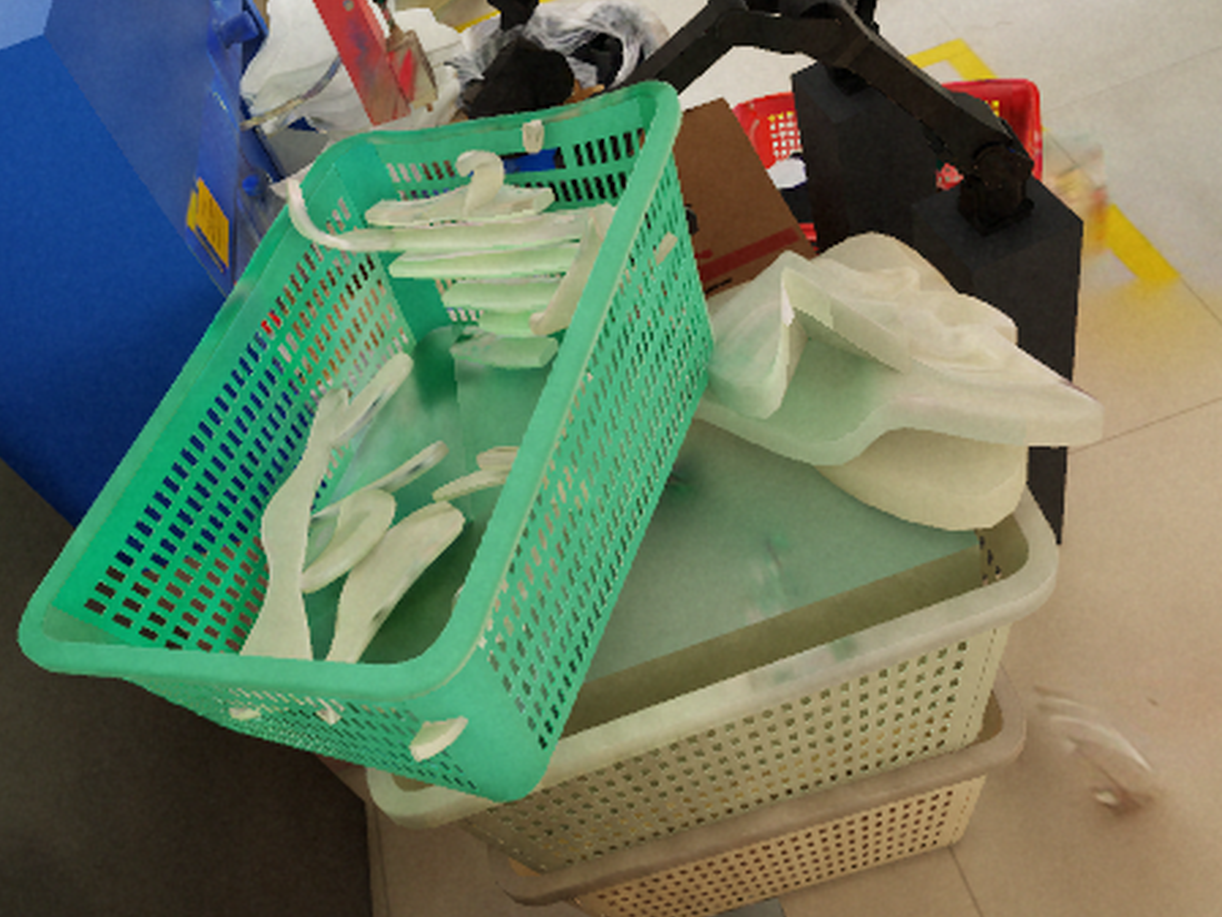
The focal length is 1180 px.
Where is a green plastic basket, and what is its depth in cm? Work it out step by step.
Location: (415, 605)
Endpoints: (265, 740), (526, 111)
Span in pixels = sqrt((526 - 265)**2 + (740 - 111)**2) = 681 px
Physical span ~ 60.8 cm
Distance from the camera = focal length * physical span / span in pixels = 1180 * 60.8 / 681 = 105.4 cm
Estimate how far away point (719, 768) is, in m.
1.189
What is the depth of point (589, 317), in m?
0.864
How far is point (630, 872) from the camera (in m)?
1.316
